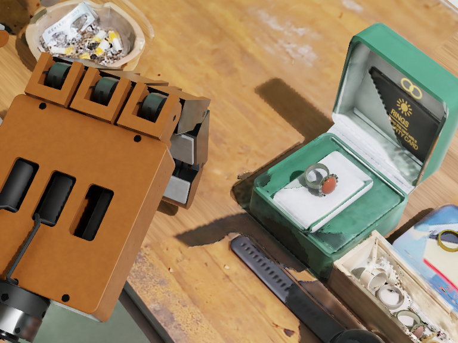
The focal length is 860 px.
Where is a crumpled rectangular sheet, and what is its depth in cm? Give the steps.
Location: (79, 15)
Endpoints: (45, 43), (89, 10)
Size in pixels = √((89 - 45)² + (43 - 10)²) = 55 px
True size ≈ 5.7 cm
Depth = focal length · true size / size in pixels = 860 · 5.7 / 55 = 89.1 cm
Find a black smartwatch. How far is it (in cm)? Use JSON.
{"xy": [264, 264], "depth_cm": 71.7}
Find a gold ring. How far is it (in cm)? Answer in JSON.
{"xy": [447, 230], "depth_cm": 72.7}
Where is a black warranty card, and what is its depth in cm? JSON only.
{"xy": [417, 139], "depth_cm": 73.2}
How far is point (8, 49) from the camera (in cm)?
85.6
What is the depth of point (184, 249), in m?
0.72
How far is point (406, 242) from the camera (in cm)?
72.0
